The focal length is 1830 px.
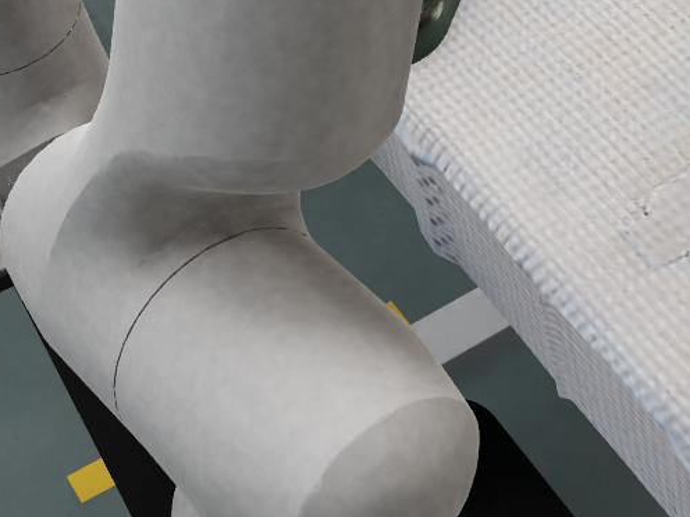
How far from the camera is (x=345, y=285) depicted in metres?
0.721

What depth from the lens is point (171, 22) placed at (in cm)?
62.8

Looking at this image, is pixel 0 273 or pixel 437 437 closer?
pixel 437 437

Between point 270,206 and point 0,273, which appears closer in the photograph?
point 270,206

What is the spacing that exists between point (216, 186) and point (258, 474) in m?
0.108

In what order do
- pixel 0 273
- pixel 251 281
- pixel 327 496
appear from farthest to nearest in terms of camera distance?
1. pixel 0 273
2. pixel 251 281
3. pixel 327 496

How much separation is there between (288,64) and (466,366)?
145.0cm

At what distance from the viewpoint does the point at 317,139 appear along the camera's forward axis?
64.8cm

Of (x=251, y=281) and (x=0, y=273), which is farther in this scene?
(x=0, y=273)

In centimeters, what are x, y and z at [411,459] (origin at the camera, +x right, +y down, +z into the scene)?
(2.4, 7.4, 67.3)

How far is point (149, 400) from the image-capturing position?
0.716m

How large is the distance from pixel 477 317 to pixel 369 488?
1401 millimetres

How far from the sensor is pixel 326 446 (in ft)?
2.185

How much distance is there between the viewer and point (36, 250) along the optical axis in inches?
30.04

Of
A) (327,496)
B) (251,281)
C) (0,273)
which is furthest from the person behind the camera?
(0,273)

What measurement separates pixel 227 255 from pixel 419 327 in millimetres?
1354

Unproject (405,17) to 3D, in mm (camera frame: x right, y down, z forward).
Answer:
(21, -85, 644)

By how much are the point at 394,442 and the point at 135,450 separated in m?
0.829

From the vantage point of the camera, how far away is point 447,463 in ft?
2.248

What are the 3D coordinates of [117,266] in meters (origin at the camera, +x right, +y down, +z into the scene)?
(-0.090, 0.003, 0.726)

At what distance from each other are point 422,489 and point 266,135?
14.5 cm

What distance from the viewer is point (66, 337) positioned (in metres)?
0.758

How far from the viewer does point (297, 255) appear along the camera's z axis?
28.73 inches
